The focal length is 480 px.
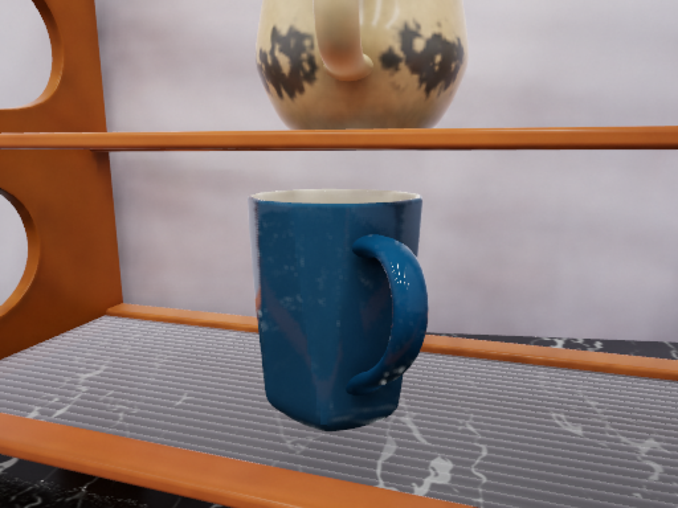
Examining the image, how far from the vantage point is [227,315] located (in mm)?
389

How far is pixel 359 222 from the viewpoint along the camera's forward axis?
0.200 metres

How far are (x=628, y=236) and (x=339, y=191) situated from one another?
0.252 m

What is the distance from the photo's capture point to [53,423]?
232 mm

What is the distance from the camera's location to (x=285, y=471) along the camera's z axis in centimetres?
19.7

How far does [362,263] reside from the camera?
0.205m

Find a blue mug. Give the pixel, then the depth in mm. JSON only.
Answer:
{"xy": [350, 303], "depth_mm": 208}

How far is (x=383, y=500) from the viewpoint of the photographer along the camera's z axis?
181 millimetres

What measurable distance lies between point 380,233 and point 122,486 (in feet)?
0.542

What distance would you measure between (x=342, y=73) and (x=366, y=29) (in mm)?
21

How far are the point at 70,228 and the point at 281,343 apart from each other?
232 mm

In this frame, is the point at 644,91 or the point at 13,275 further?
the point at 13,275

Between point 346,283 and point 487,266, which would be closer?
point 346,283

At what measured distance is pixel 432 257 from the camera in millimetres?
402

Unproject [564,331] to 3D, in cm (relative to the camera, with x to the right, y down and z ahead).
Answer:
(18.8, 6.4, 40.4)

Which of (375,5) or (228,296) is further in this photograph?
(228,296)

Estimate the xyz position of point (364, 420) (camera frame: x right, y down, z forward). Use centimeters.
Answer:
(1.2, 7.9, 23.2)

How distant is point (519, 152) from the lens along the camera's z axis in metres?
0.378
